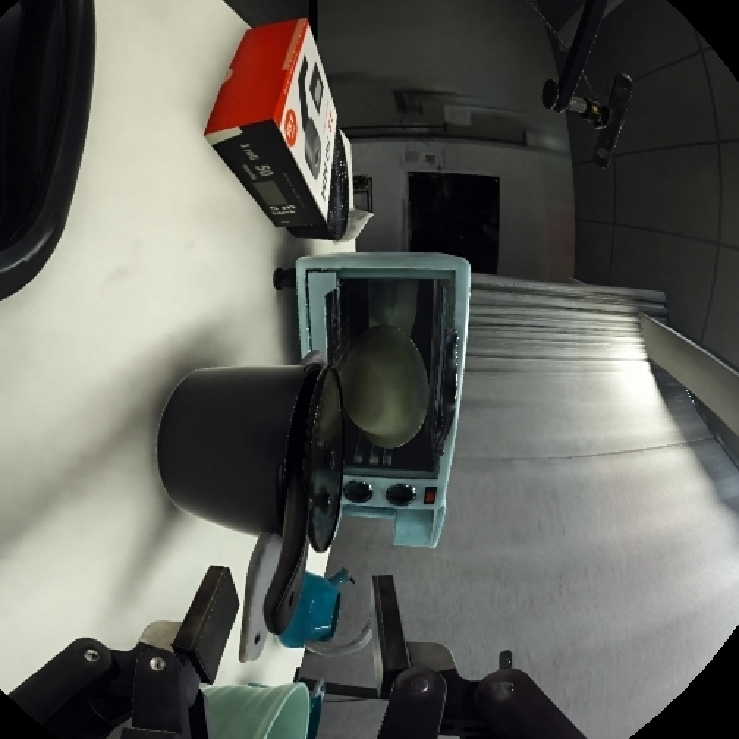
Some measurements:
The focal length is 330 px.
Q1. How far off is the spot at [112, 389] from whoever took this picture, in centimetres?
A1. Approximately 12.5 centimetres.

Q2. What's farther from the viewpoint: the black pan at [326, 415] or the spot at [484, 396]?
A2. The spot at [484, 396].

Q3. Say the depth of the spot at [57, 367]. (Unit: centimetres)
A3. Approximately 9.2 centimetres.

